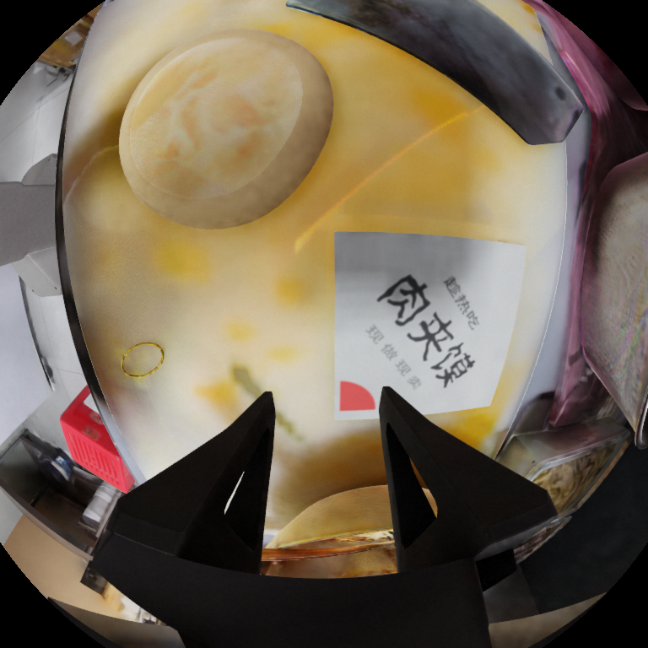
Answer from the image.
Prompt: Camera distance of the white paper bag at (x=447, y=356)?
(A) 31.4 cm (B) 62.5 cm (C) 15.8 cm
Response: (C)

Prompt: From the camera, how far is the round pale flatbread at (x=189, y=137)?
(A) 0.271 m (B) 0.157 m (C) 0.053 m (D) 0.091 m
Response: (D)

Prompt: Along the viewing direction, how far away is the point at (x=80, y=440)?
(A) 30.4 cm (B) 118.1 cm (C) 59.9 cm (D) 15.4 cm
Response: (C)

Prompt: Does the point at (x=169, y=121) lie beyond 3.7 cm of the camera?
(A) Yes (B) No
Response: (A)

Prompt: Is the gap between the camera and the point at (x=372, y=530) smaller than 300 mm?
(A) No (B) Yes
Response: (B)

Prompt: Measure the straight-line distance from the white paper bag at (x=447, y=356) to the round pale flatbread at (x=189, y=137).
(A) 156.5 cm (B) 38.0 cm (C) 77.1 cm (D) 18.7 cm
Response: (D)

